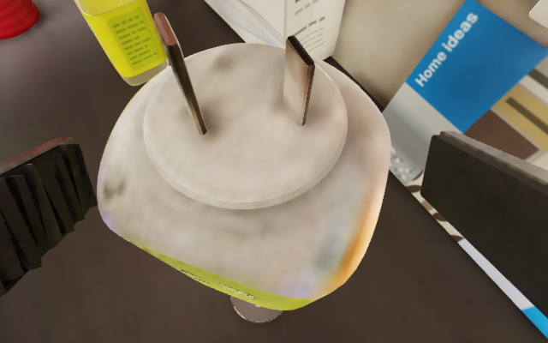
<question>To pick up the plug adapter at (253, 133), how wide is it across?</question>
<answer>5.2 cm</answer>
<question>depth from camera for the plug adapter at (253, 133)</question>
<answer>5.0 cm</answer>
